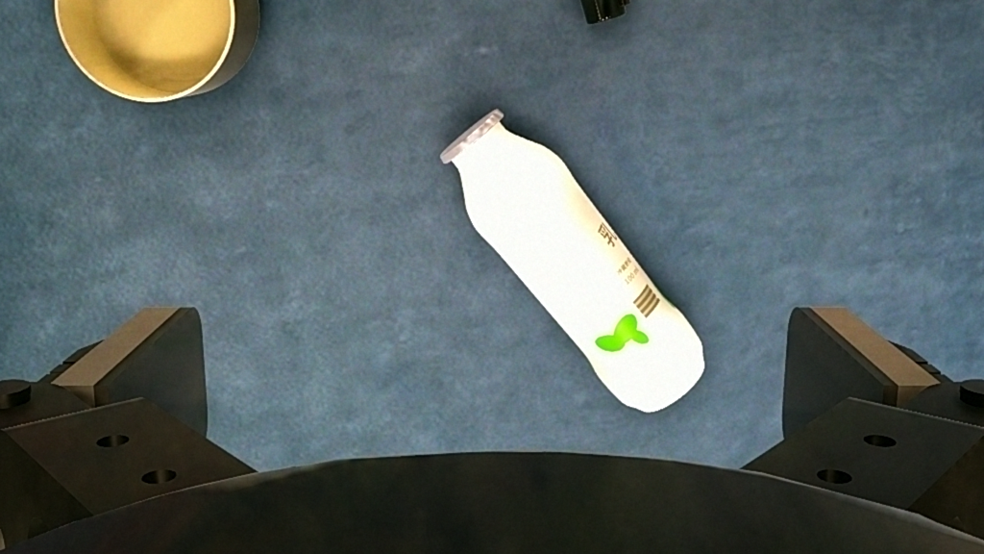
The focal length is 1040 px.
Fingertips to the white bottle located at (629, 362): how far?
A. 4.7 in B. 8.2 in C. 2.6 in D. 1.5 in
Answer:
B
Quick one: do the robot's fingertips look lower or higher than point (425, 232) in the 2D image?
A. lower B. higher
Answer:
A
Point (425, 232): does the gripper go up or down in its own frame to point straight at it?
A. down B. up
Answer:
A
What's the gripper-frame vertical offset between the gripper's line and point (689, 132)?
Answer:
up: 0.5 in
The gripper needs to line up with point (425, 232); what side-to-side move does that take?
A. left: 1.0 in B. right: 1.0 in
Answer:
A
